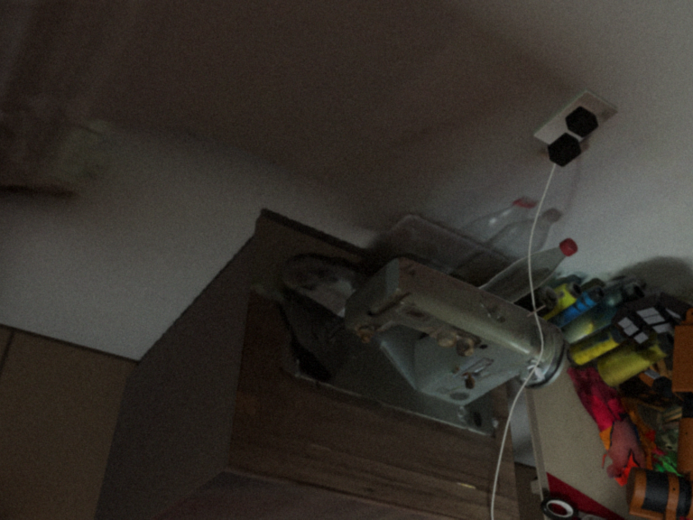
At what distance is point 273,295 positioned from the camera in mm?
1257

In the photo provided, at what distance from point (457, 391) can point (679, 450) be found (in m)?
0.39

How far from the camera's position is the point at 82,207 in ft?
4.57

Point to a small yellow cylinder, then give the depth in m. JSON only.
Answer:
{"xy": [577, 355], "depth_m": 1.537}

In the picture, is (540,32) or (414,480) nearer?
(540,32)

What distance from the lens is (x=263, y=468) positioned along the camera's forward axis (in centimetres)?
108.3

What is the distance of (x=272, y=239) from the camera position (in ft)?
4.33

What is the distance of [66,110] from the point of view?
3.904 ft

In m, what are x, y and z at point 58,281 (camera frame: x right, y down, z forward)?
(-0.637, 0.047, 1.603)

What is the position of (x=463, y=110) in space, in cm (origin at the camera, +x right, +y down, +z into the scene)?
(19.3, -24.7, 117.0)

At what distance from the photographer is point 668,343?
1.46 meters

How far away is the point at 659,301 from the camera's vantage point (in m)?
1.28

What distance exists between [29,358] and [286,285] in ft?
2.73

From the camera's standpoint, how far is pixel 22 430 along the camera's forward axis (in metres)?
1.67

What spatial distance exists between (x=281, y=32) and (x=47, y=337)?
3.685 feet

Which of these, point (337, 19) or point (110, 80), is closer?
point (337, 19)

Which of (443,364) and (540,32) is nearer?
(540,32)

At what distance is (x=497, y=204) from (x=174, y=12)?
0.68 meters
